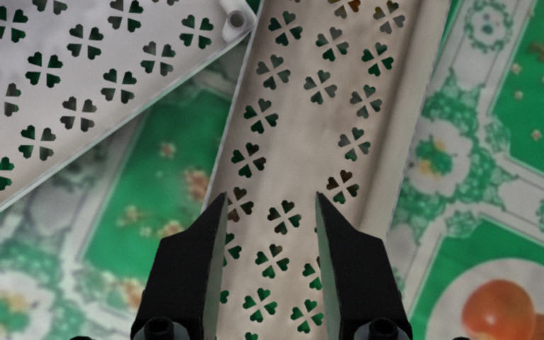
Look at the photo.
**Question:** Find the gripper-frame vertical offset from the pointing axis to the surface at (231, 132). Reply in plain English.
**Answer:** In the tool frame, the vertical correction needed to align with the surface at (231, 132) is 0.042 meters down.

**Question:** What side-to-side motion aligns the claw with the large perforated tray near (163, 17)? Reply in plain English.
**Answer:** 0.060 meters to the left or so.

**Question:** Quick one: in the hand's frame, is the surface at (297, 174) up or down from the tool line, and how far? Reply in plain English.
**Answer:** For the arm to point straight at the surface at (297, 174), its up/down shift in the gripper's own frame is 0.067 meters down.

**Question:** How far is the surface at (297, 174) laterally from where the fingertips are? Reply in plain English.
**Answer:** Close to 0.015 meters to the right.

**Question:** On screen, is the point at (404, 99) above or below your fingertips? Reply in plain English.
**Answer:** In the picture, the point at (404, 99) is above the fingertips.

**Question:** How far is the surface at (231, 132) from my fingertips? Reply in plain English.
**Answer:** Roughly 0.151 meters.

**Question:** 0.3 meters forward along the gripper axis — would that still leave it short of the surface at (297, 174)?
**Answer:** No.

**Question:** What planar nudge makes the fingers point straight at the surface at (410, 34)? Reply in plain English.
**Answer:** 0.084 meters to the right and 0.003 meters up, then it's aligned.

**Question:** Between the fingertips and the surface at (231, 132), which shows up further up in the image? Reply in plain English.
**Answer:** The surface at (231, 132) is further up in the image.

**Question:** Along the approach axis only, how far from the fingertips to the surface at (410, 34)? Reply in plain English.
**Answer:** Estimated 0.188 meters.

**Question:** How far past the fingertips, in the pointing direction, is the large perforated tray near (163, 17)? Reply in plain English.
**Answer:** Looks like 0.166 meters.

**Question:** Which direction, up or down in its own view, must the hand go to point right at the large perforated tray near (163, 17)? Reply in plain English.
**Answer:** In the picture, up.

